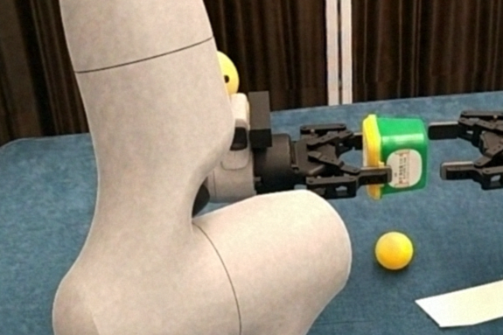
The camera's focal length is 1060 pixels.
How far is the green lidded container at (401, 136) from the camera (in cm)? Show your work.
Real size ≈ 8.9 cm
Edge pixels: (400, 119), (404, 191)
Size in the image = √((404 - 400)² + (191 - 119)²) = 72 px
Distance from the camera = focal length × real size / size in the image = 1060 × 8.9 / 72 = 131.0 cm
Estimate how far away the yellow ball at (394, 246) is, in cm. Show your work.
Real size ≈ 4.9 cm
Edge pixels: (394, 232), (394, 269)
Size in the image = 269 - 232 = 37 px
Distance from the camera = focal length × real size / size in the image = 1060 × 4.9 / 37 = 140.4 cm
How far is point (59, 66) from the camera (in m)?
2.141
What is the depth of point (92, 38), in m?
0.767
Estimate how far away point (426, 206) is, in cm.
156.0
